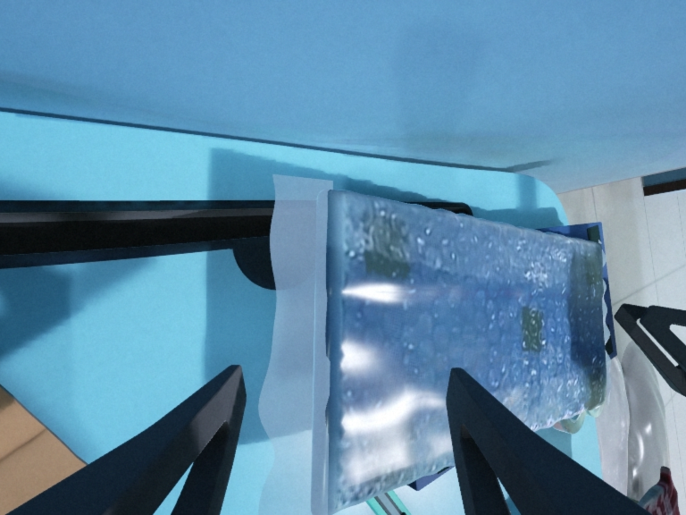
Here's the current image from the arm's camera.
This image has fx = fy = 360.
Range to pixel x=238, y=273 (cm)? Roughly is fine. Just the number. 16
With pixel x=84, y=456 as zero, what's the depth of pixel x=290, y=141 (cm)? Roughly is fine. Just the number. 6
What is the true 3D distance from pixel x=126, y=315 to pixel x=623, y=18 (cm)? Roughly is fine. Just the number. 20
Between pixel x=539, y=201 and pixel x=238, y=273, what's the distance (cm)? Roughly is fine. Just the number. 27
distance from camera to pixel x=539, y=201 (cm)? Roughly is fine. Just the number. 31
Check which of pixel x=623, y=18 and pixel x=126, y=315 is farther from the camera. pixel x=126, y=315
